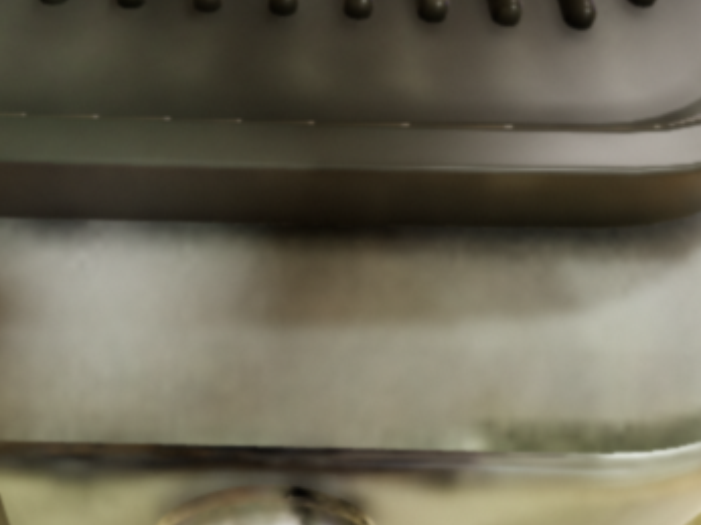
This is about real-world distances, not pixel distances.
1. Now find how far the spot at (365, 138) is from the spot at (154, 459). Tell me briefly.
Somewhere around 4.7 cm.
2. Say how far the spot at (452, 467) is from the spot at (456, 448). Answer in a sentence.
It's about 0.4 cm.
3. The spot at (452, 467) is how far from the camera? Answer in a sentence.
I'd say 10.2 cm.
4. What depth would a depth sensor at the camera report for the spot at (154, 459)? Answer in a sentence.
I'd say 9.6 cm.
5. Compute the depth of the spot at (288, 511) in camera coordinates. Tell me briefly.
10.1 cm.
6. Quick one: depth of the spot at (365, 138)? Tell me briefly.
Estimated at 9.1 cm.
